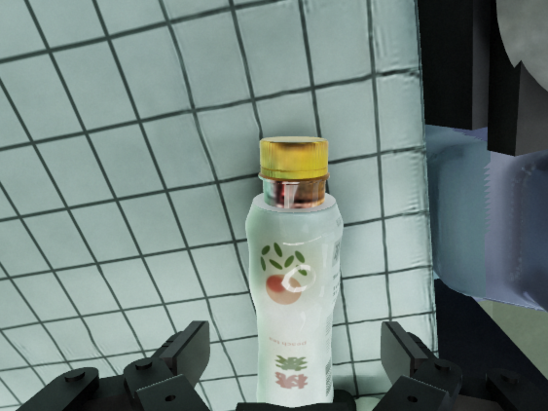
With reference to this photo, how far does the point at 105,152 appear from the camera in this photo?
20.8 cm

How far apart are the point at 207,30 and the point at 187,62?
0.84 inches

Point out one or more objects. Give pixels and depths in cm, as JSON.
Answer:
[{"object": "bottle", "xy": [295, 253], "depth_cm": 15.3}]

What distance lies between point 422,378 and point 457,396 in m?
0.01

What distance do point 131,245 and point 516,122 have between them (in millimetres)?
266

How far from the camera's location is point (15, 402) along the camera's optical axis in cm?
29.6

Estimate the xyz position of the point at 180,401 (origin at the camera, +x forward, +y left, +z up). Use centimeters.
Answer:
(7.0, 2.3, -4.9)

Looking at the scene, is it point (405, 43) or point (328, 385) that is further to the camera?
point (328, 385)

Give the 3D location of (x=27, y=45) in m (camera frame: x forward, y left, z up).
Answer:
(0.192, 0.141, 0.091)

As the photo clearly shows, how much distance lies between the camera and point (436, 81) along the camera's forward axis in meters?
0.22

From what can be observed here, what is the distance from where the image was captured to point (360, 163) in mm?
192

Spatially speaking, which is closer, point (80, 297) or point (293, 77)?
point (293, 77)

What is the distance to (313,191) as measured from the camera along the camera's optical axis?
15.7 centimetres

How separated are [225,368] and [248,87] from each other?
23.9 centimetres

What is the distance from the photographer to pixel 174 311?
0.24 metres

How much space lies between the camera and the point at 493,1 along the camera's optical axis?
0.525ft

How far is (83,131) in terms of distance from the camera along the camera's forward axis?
20.5 cm

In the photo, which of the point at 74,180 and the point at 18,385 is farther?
the point at 18,385
